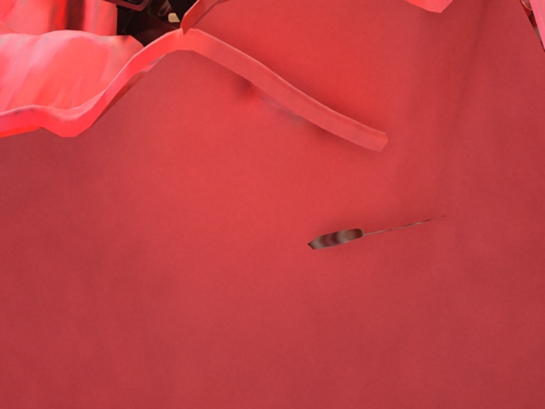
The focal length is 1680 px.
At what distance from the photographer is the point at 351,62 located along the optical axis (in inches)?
23.65

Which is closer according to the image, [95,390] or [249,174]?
[249,174]

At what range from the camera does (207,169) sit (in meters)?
0.612

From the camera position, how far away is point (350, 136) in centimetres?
60.0

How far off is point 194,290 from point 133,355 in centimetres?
3.8

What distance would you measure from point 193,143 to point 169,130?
1.2 centimetres

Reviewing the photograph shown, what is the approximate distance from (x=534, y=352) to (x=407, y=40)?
138 mm

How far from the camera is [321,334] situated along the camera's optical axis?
645mm

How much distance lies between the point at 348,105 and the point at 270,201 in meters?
0.047

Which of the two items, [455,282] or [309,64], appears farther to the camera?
[455,282]

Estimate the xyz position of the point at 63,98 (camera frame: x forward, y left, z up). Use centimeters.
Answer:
(65.6, 8.2, 4.1)

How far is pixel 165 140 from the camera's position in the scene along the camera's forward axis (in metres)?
0.600

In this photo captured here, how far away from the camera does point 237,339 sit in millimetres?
644

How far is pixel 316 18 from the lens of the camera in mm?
589

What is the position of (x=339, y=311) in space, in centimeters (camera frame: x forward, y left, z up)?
(64.2, -2.6, -4.1)

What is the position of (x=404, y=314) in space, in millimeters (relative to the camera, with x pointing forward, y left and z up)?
(646, -51, -42)

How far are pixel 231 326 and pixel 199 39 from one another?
0.126 m

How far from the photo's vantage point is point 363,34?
23.42 inches

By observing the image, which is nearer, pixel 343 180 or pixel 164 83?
pixel 164 83

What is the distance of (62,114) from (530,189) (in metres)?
0.171

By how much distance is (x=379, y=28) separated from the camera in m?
0.593
